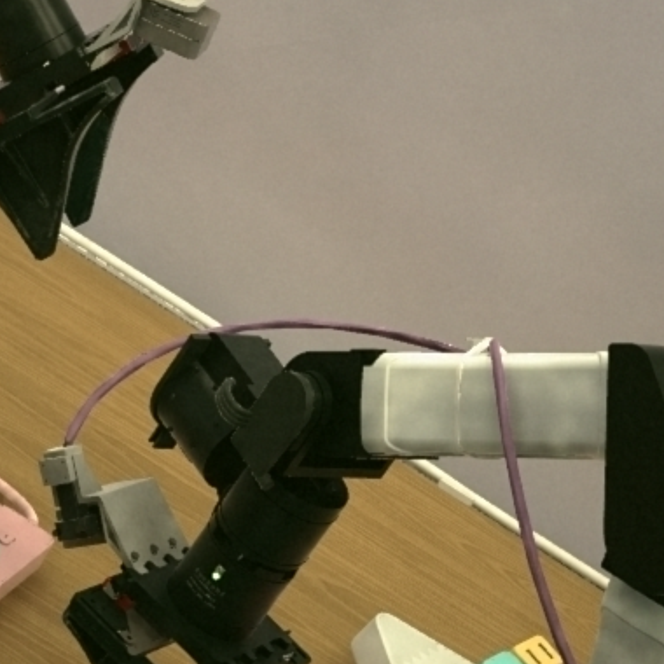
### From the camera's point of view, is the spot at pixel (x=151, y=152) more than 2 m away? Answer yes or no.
Yes.

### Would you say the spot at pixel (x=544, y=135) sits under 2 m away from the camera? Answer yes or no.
No.

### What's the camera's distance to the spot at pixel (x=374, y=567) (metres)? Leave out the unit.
2.37

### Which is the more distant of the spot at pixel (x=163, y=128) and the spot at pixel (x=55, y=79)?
spot at pixel (x=163, y=128)

